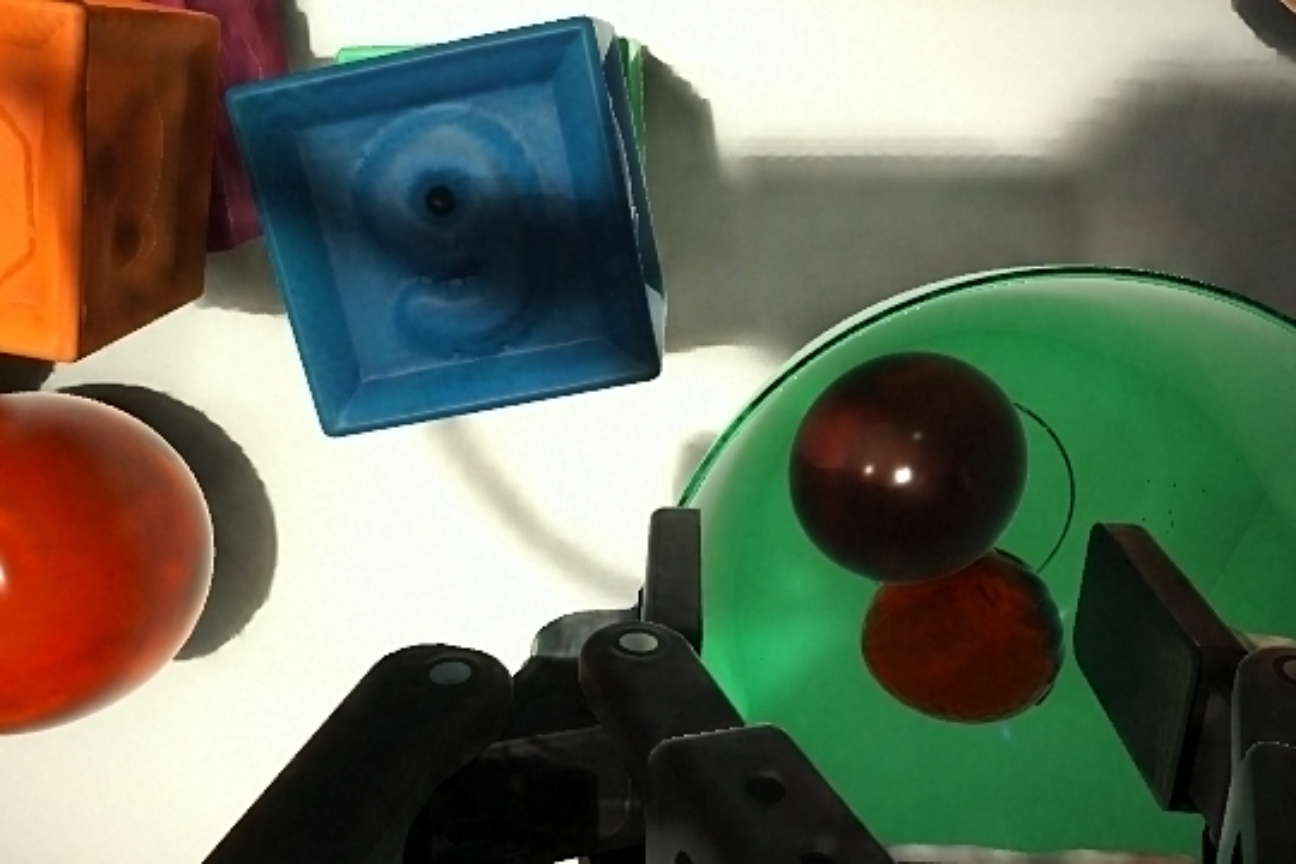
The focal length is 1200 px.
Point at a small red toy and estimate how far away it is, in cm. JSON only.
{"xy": [934, 634], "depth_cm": 26.8}
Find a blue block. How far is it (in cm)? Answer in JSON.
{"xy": [397, 200], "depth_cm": 17.7}
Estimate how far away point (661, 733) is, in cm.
10.8
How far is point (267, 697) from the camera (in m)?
0.325
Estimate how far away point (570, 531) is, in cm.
30.8
